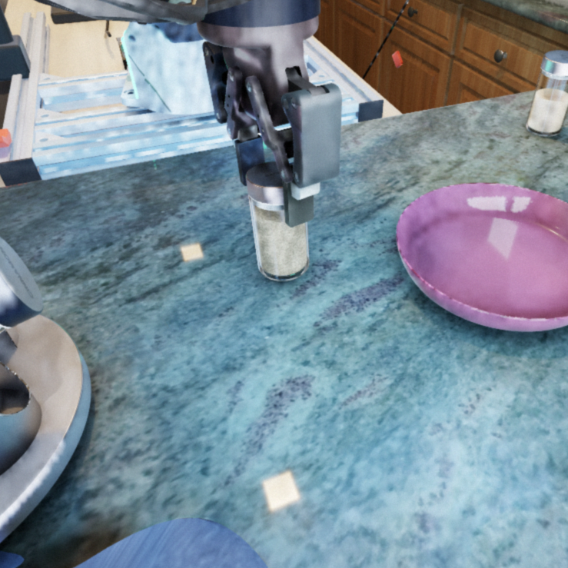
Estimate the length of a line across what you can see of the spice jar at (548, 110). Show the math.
Actual size ~ 7.2 cm
Opposite edges: (542, 135), (558, 76)
Size in the image = sqrt((558 - 542)**2 + (135 - 76)**2) = 61 px
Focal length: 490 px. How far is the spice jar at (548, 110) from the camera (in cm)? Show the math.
Depth = focal length * actual size / size in the image = 490 * 7.2 / 61 = 57.8 cm
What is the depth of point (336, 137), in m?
0.293
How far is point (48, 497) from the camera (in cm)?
27.7
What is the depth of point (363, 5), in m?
1.930
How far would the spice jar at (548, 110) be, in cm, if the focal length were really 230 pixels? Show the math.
Depth = focal length * actual size / size in the image = 230 * 7.2 / 61 = 27.1 cm
